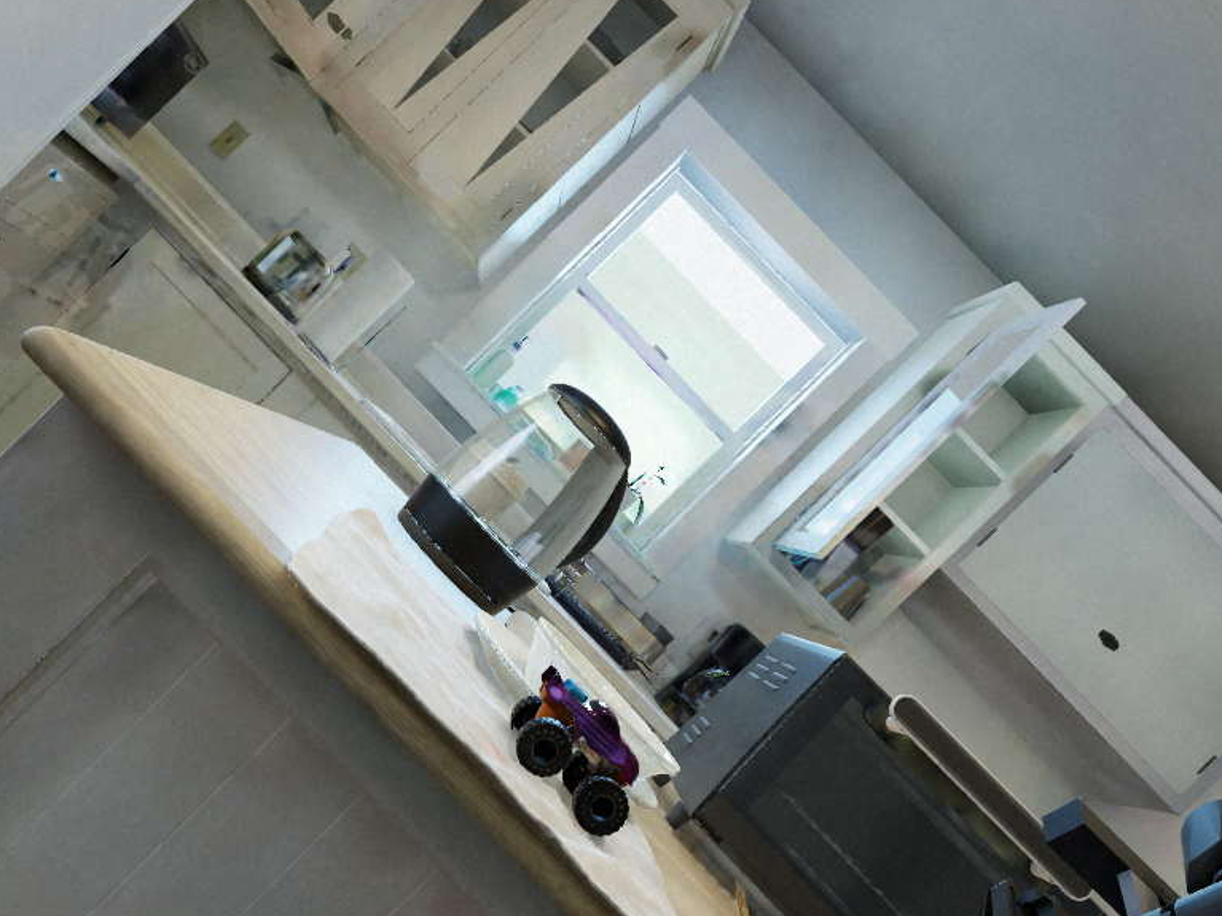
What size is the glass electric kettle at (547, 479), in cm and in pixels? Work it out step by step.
Real size ≈ 20.3 cm
Opposite edges: (450, 560), (616, 422)
Apparent size = sqrt((616 - 450)^2 + (560 - 422)^2) = 216 px
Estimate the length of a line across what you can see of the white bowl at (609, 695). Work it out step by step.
Real size ≈ 13.2 cm
Opposite edges: (538, 622), (680, 770)
Apparent size = sqrt((680 - 538)^2 + (770 - 622)^2) = 205 px
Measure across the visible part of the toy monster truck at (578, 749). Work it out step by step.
Real size ≈ 7.6 cm
Opposite edges: (527, 697), (629, 802)
Apparent size = sqrt((629 - 527)^2 + (802 - 697)^2) = 146 px
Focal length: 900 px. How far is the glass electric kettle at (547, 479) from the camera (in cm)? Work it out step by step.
Depth = focal length * real size / apparent size = 900 * 20.3 / 216 = 84.6 cm
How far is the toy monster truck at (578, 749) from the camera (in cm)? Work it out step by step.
Depth = focal length * real size / apparent size = 900 * 7.6 / 146 = 46.8 cm
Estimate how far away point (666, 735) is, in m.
2.00
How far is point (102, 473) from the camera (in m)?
0.42
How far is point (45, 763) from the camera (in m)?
0.44
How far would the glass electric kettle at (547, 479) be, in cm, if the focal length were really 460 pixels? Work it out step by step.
Depth = focal length * real size / apparent size = 460 * 20.3 / 216 = 43.2 cm
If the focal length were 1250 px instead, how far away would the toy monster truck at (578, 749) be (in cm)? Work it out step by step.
Depth = focal length * real size / apparent size = 1250 * 7.6 / 146 = 65.1 cm
